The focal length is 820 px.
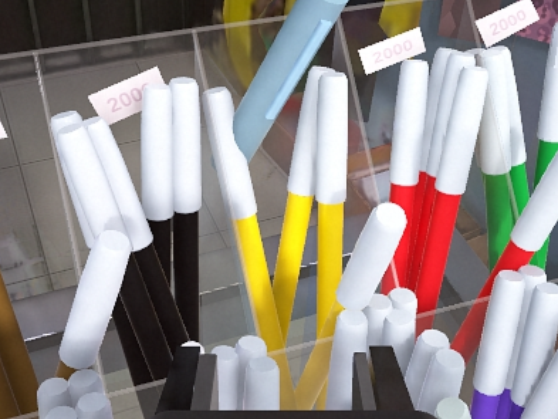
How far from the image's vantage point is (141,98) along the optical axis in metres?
0.238

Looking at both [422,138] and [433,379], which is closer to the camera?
[433,379]

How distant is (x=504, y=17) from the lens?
0.264 meters

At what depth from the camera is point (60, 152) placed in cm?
23.0

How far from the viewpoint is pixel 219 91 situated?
23.9 cm

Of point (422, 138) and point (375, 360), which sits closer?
point (375, 360)

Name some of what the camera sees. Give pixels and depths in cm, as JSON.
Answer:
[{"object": "red marker", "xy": [526, 239], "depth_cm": 23.7}, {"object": "light blue pen", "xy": [288, 63], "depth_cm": 21.5}, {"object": "yellow marker", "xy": [287, 263], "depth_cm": 26.8}, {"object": "black marker", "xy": [145, 254], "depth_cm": 24.2}]

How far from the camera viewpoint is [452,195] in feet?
0.856

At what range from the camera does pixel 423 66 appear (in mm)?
257

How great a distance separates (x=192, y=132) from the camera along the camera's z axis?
23.7cm

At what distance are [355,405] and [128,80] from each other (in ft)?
0.427

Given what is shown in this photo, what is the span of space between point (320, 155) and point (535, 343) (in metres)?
0.085

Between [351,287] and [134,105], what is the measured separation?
0.083m

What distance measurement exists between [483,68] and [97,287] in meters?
0.136

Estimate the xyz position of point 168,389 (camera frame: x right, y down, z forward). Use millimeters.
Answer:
(-18, 29, 130)

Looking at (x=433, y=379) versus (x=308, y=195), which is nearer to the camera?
(x=433, y=379)

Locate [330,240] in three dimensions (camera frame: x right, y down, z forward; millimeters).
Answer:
(16, 10, 260)

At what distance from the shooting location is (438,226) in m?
0.266
